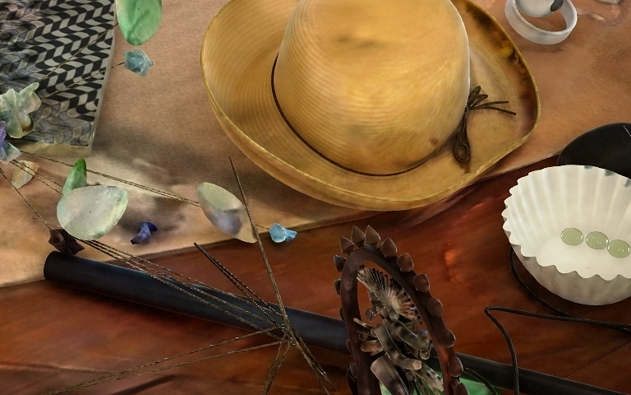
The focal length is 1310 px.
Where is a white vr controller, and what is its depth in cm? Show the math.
Position in the image: (539, 6)
Edge pixels: (508, 22), (576, 22)
Apparent size = 576 - 508 = 68 px
True size ≈ 7.0 cm
Distance = focal length × true size / apparent size = 1310 × 7.0 / 68 = 134.9 cm
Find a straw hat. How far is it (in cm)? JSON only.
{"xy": [358, 113], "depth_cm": 109.8}
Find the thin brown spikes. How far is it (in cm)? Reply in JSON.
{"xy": [290, 328], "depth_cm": 88.0}
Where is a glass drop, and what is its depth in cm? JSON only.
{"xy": [595, 239], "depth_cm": 110.4}
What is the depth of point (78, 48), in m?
1.30
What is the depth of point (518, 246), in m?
1.04
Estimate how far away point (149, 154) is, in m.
1.20
